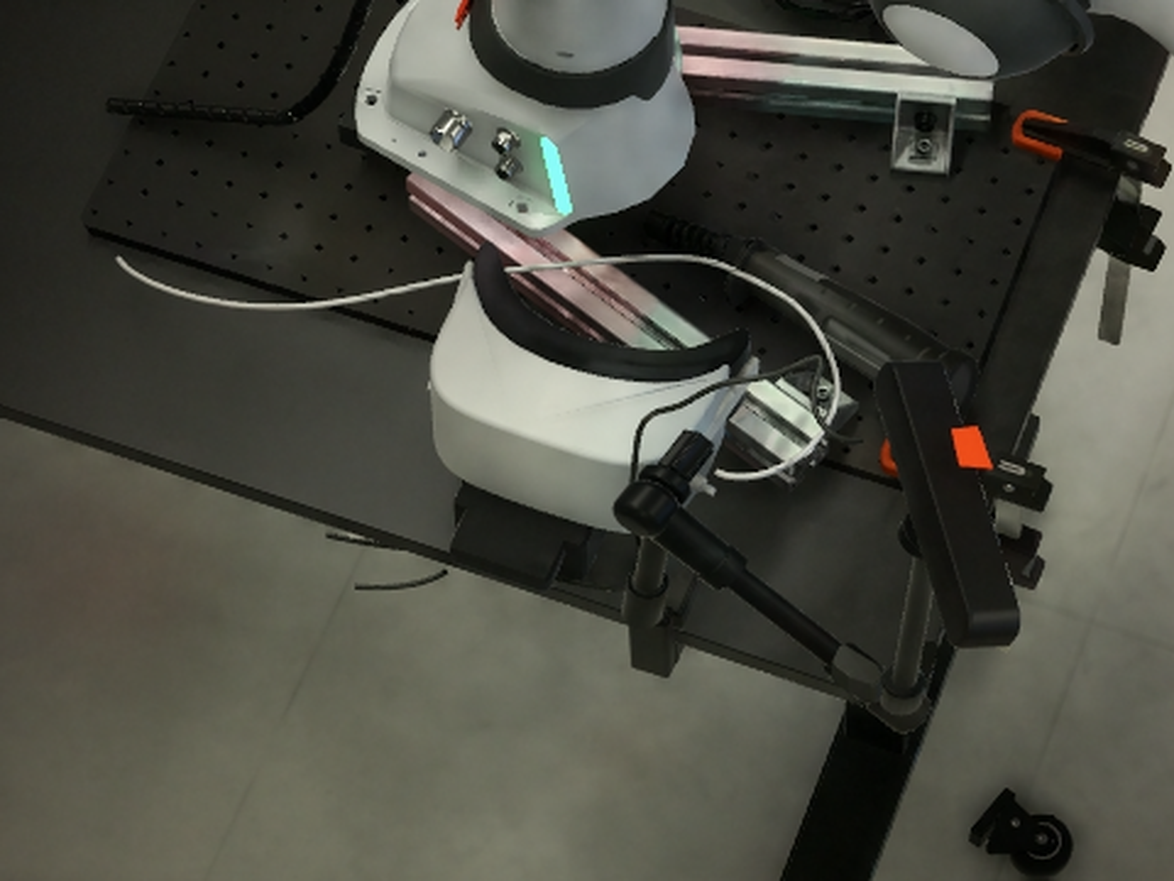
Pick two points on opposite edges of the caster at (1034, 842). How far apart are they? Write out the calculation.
Real size ≈ 8.0 cm
Edge pixels: (983, 812), (1068, 862)
Size in the image = √((1068 - 983)² + (862 - 812)²) = 99 px
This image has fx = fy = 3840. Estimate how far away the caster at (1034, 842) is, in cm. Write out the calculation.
Distance = focal length × real size / size in the image = 3840 × 8.0 / 99 = 310.3 cm
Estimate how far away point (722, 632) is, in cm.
243.2
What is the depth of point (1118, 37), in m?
2.655
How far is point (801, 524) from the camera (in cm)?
247.0
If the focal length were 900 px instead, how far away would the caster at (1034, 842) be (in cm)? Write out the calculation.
Distance = focal length × real size / size in the image = 900 × 8.0 / 99 = 72.7 cm
